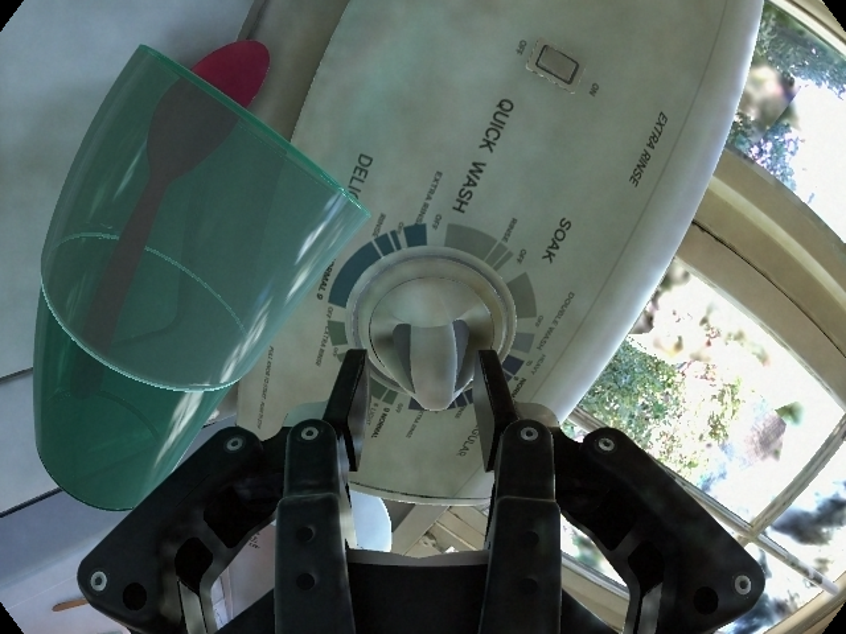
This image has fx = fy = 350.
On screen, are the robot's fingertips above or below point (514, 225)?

below

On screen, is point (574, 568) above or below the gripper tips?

below

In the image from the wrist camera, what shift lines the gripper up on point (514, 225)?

0.036 m to the right and 0.046 m up

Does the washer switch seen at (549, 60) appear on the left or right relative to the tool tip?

right

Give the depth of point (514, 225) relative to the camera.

about 0.130 m

